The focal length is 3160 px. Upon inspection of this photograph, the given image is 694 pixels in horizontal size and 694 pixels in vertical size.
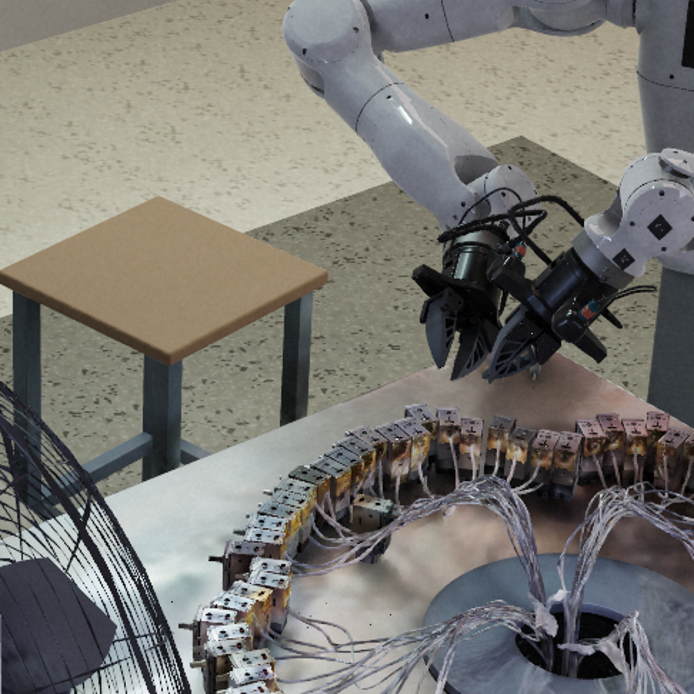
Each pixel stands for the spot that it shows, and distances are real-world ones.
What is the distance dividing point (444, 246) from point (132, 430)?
171.7 centimetres

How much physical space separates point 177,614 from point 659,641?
479 mm

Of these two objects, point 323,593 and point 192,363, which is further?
point 192,363

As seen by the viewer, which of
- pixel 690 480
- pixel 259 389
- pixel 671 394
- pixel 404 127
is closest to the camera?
pixel 690 480

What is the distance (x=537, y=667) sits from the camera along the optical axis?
3076mm

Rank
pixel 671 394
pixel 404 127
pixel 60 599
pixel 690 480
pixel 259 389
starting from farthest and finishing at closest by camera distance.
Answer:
pixel 259 389, pixel 671 394, pixel 404 127, pixel 690 480, pixel 60 599

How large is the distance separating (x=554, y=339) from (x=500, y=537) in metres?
0.216

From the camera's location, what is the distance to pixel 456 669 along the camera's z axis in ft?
10.066

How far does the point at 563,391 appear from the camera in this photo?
3.563 metres

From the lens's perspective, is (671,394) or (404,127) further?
(671,394)

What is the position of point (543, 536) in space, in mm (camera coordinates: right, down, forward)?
(206, 198, 3304)

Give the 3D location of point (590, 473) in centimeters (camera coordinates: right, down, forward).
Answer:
(26.0, 13.5, 337.6)

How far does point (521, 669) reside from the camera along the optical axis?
3.073 meters

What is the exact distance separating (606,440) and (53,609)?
903 millimetres

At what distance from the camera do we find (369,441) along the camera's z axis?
10.901 feet

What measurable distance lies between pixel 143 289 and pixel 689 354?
893 millimetres

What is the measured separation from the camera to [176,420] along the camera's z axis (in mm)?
4348

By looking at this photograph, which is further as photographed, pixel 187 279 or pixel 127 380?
pixel 127 380

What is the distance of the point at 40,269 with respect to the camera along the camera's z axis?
444.4 centimetres

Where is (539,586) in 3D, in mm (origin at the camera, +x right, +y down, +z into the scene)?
(192, 239, 3147)

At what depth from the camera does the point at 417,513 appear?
10.447 feet

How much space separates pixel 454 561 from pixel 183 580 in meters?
0.282

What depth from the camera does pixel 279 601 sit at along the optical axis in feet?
10.149
